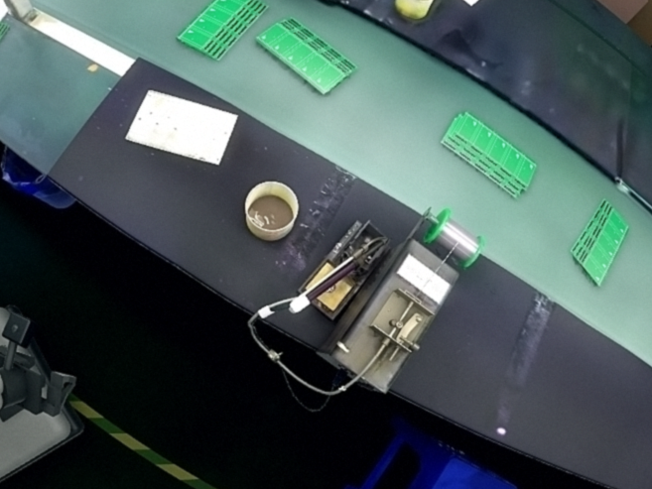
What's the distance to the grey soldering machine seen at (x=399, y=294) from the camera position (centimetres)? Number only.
59.4
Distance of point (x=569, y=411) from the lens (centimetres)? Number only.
73.1
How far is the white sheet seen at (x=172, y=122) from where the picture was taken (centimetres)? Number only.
73.4
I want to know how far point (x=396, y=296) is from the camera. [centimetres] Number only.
59.9
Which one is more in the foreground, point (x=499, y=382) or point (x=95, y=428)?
point (x=499, y=382)
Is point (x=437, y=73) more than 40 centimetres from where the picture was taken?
Yes.
